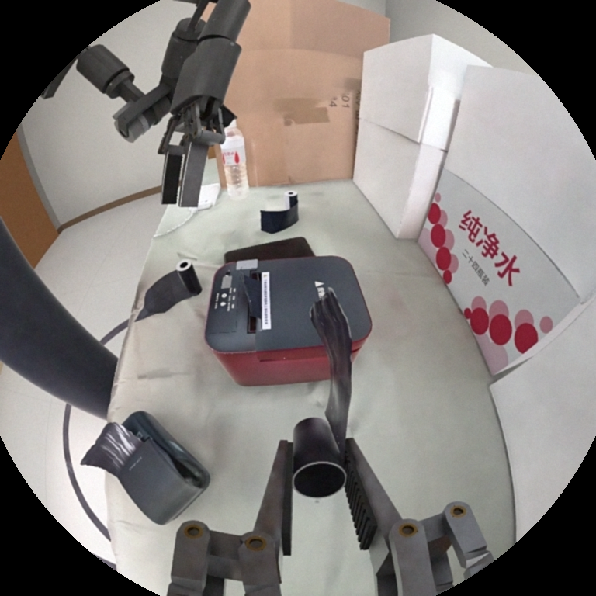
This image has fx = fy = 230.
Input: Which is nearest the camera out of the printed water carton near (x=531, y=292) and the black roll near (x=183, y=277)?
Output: The printed water carton, by the look of it.
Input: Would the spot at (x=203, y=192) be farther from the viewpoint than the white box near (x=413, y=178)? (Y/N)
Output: Y.
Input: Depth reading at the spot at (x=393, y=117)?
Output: Around 0.340 meters.
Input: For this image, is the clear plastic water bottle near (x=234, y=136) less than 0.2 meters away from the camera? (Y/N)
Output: N.
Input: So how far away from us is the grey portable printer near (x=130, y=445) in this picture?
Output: 0.154 meters.
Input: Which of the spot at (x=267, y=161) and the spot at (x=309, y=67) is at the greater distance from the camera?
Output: My answer is the spot at (x=267, y=161).
